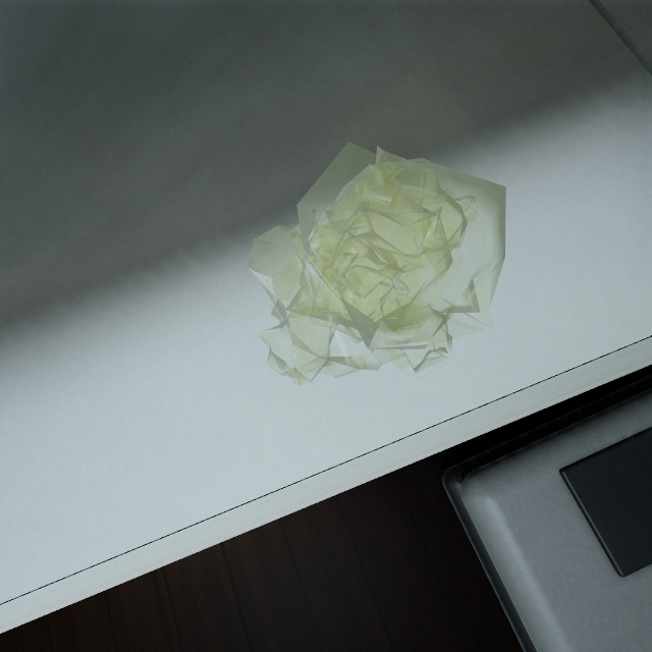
Prompt: how far past the crumpled plastic scrap at (414, 231) is pixel (580, 221), depth-wise
A) 6.8 cm
B) 13.9 cm
C) 28.6 cm
Response: A

Prompt: Which has the larger depth value, pixel (160, 46) or pixel (160, 451)?
A) pixel (160, 46)
B) pixel (160, 451)
Response: A

Prompt: how far between pixel (122, 209) and the crumpled plastic scrap at (414, 231)
A) 18.0 cm
B) 3.9 cm
C) 10.8 cm
D) 6.5 cm
Response: A

Prompt: How far is pixel (260, 441) away from pixel (4, 217)?
A) 20.7 cm
B) 40.8 cm
Response: A

Prompt: In three-dimensional space, how far apart are pixel (160, 451) and pixel (580, 221)?
A) 47.2 cm
B) 6.3 cm
C) 12.4 cm
D) 24.2 cm
Response: D

Prompt: the camera and pixel (122, 209) less than 50 cm apart?
A) No
B) Yes
Response: B

